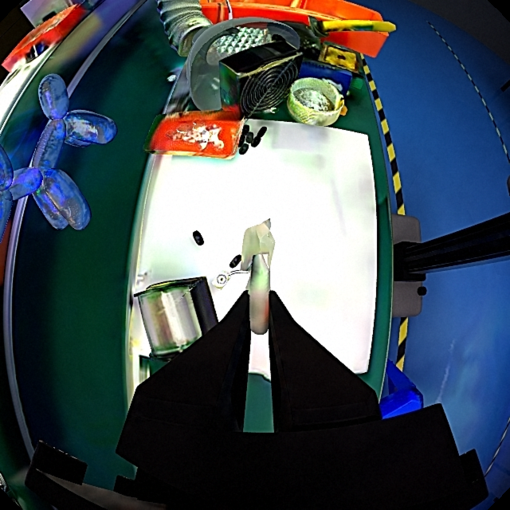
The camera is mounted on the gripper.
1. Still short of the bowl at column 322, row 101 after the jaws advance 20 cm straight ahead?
yes
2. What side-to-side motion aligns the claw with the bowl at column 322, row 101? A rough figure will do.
Should be 10 cm to the right.
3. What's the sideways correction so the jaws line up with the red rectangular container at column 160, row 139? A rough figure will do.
Just about 16 cm to the left.
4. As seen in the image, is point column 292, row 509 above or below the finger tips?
Point column 292, row 509 appears below the finger tips in the image.
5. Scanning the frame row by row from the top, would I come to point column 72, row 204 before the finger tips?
Yes.
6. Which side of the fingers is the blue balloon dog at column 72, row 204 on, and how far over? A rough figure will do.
That's 27 cm to the left.
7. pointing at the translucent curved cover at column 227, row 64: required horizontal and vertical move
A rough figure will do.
About 5 cm to the left and 17 cm up.
